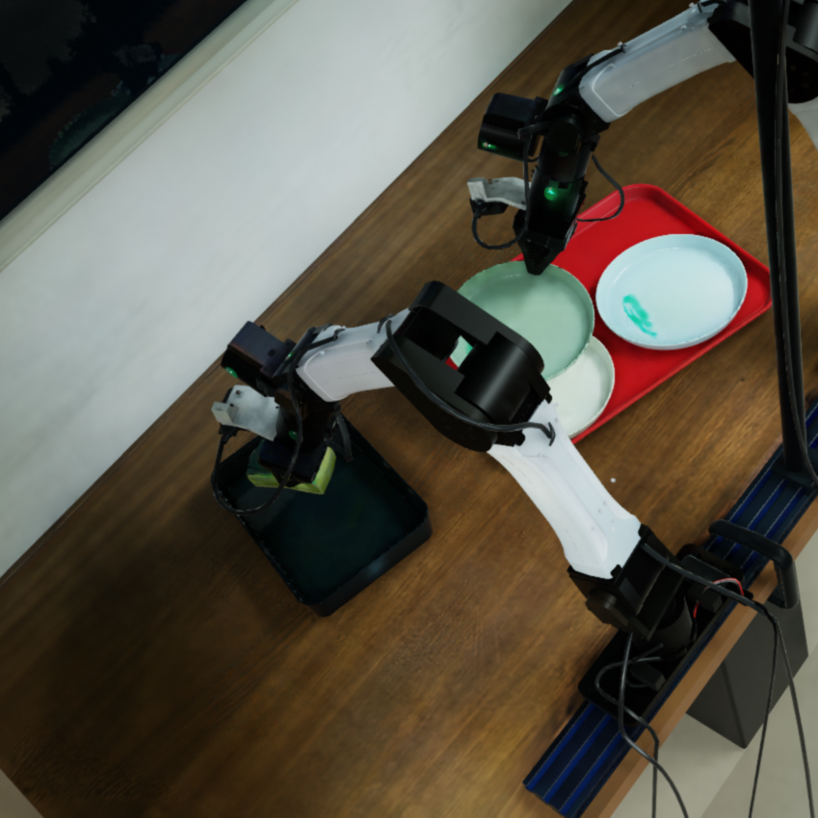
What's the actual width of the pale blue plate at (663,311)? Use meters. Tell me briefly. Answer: Close to 0.18 m.
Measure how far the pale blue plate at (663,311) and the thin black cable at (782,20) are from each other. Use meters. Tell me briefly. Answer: My estimate is 0.69 m.
